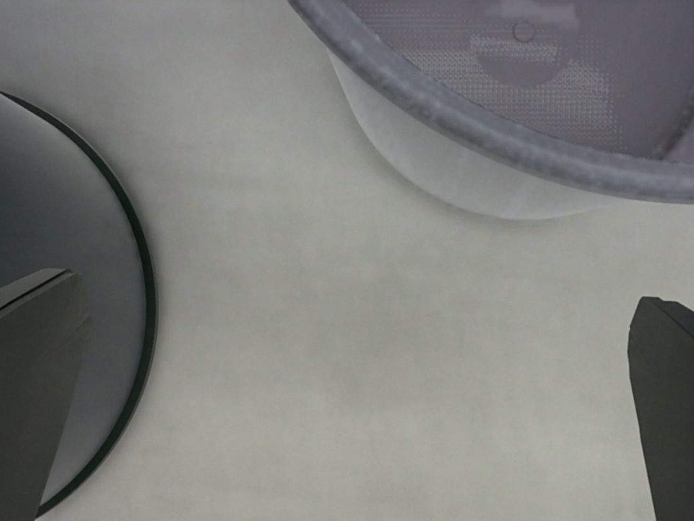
please estimate depth for point (673, 413)
Answer in cm. A rough figure will do. Don't use digits. thirteen centimetres
How far does the camera sit from point (367, 135) in cm? A rough figure will do. Don't use digits. forty-eight centimetres
How far away from the viewer does point (430, 454) sit in cm? A rough figure will do. Don't use digits. forty-nine centimetres
Please report the distance between the lens and point (173, 227). Answer in cm. A rough figure will do. Don't use digits. fifty centimetres
Looking at this photo, what's the depth of point (626, 133) in cm? A rough figure will do. Don't use digits. forty-nine centimetres
How far from point (367, 135) is point (430, 454) in cm? A rough figure will do. Don't use digits. sixteen centimetres
What is the distance between point (359, 465) and point (173, 227), measured point to point in cm? A rough figure will do. Don't use digits. fifteen centimetres
